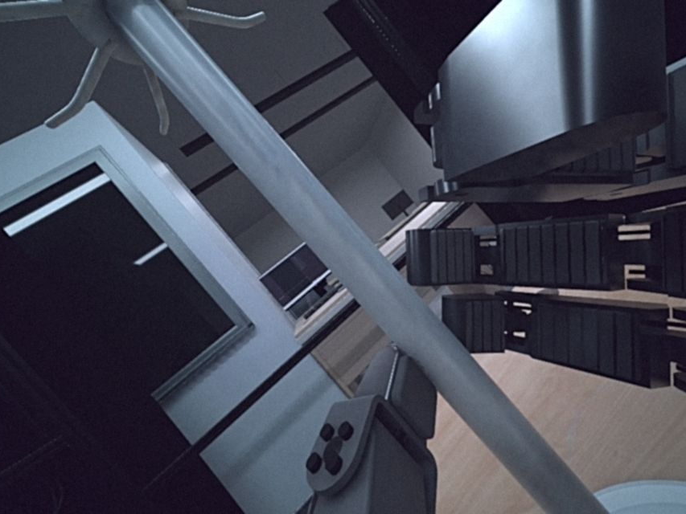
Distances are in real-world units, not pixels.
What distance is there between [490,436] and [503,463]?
0.015 metres

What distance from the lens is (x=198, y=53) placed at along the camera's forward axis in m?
0.085

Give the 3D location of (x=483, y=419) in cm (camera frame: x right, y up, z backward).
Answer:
(4.9, -5.6, -8.2)

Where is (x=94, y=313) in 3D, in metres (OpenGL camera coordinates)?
(-1.171, -0.270, -1.211)

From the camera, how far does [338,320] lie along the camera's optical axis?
1074mm

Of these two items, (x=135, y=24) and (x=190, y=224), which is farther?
(x=190, y=224)

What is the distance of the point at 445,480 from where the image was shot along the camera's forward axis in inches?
11.95

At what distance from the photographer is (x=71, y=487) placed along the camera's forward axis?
88.0cm

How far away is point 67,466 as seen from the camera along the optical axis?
80.7 cm

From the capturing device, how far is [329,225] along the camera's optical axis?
8.2 centimetres

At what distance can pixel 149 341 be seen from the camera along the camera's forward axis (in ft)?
4.041

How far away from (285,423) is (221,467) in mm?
336

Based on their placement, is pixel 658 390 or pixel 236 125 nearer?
pixel 236 125

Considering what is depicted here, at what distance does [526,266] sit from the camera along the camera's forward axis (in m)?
0.086

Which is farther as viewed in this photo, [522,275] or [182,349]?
[182,349]

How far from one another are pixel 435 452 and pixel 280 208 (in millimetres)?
424

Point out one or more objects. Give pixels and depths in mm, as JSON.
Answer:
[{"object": "white hook stand", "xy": [264, 160], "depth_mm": 83}]

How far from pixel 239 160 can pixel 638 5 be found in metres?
0.091
